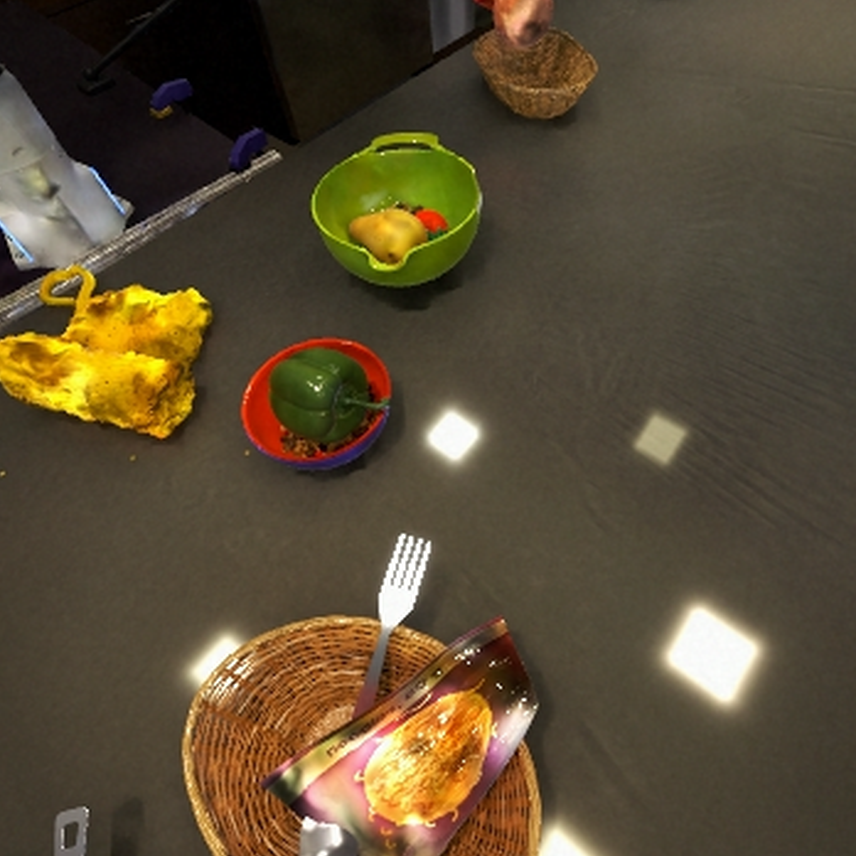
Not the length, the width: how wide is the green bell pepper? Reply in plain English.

Probably around 8.6 centimeters.

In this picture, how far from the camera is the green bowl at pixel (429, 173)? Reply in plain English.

The camera is 65.8 centimeters from the green bowl at pixel (429, 173).

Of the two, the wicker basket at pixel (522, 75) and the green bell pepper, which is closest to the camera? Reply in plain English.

the green bell pepper

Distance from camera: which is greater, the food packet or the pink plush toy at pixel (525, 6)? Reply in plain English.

The pink plush toy is more distant.

